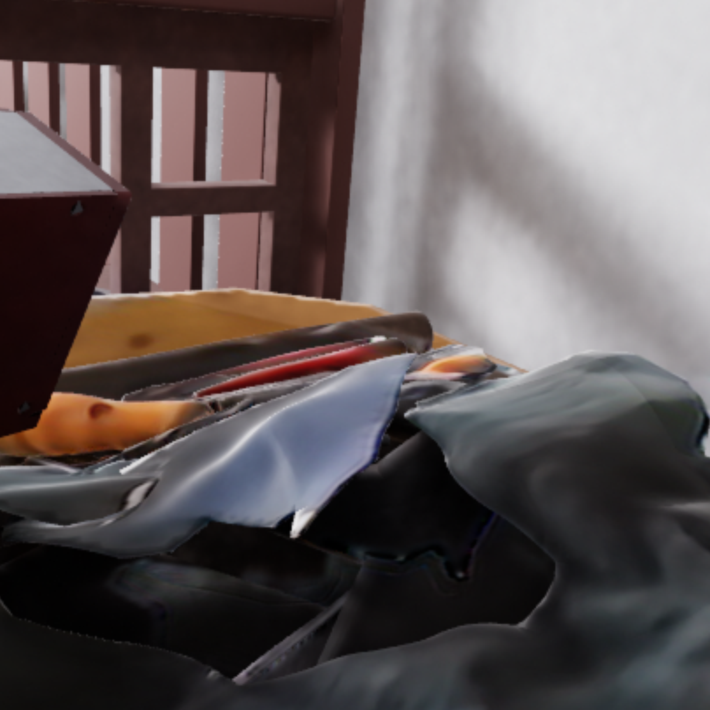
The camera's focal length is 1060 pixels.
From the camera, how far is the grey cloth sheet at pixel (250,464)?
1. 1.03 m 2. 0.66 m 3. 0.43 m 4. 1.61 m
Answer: 3
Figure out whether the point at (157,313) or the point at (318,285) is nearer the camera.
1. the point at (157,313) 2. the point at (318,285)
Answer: 1
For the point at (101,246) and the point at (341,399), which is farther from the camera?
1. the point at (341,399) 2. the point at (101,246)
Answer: 1
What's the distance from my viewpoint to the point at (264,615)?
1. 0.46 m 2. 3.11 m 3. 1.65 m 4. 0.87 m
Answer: 1
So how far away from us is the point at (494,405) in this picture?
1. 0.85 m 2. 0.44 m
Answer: 2
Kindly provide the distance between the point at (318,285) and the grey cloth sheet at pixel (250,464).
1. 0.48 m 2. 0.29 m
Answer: 1
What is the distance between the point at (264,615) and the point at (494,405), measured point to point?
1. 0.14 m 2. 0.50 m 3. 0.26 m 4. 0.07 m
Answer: 1
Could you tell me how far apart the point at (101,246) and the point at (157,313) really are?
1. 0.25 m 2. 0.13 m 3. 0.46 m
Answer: 3
